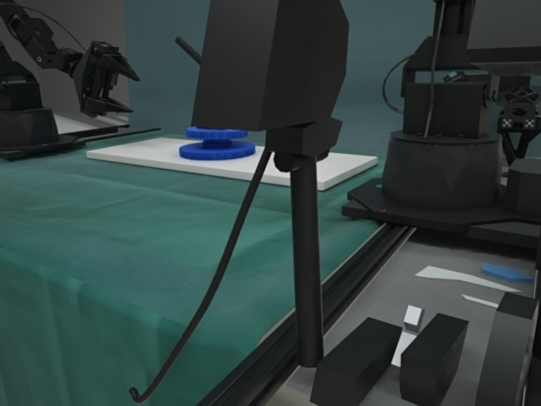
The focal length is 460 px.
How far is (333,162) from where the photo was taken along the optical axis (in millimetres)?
804

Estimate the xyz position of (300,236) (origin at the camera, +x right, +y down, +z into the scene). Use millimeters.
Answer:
(17, 19, 260)

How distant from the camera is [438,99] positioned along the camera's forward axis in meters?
0.52

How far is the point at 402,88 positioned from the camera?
1.784ft

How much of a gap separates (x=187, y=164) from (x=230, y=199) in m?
0.20

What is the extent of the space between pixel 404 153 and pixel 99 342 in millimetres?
365

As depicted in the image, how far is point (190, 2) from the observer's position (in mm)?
1205

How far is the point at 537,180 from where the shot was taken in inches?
18.04

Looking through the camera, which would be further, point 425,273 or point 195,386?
point 425,273

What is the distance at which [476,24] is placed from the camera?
0.19 m

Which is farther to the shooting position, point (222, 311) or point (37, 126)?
point (37, 126)

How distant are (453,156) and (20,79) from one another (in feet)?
3.23

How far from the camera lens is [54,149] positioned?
103.2 centimetres

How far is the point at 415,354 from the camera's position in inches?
9.93

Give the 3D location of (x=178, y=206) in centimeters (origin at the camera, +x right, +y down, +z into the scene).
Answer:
(-12.6, 0.5, 62.3)

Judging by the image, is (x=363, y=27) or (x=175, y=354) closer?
(x=175, y=354)

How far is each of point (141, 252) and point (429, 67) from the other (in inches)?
14.80

